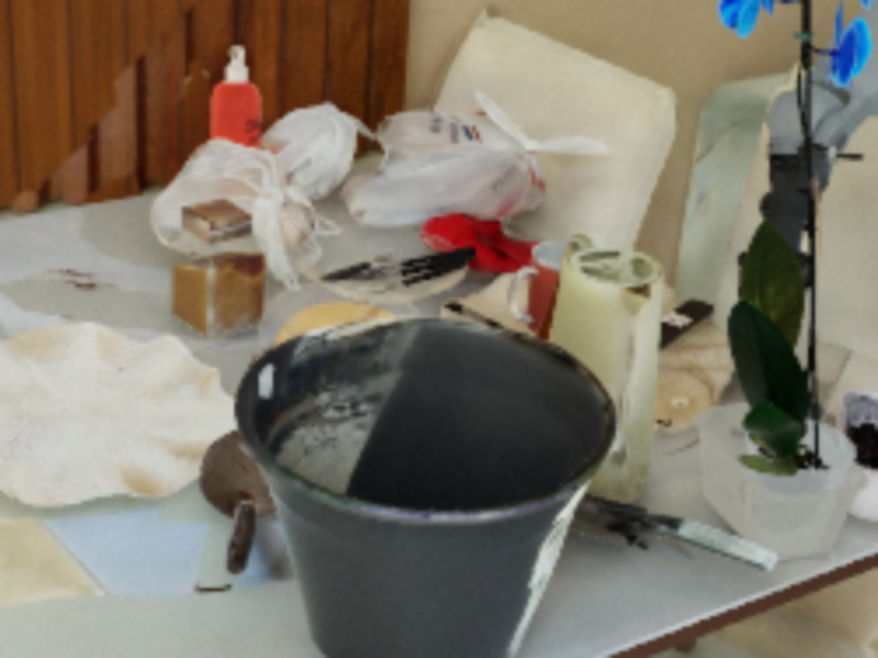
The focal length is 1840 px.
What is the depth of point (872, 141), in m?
2.678
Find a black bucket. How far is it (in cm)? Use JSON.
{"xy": [411, 498], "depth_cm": 182.2}
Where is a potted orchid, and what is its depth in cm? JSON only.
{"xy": [757, 362], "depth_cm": 176.2}
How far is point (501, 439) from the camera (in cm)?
179.2
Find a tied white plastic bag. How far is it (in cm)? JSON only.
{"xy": [473, 180], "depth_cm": 247.3}
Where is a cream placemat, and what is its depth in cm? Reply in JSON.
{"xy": [110, 397], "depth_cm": 206.1}
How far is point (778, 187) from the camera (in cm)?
221.2
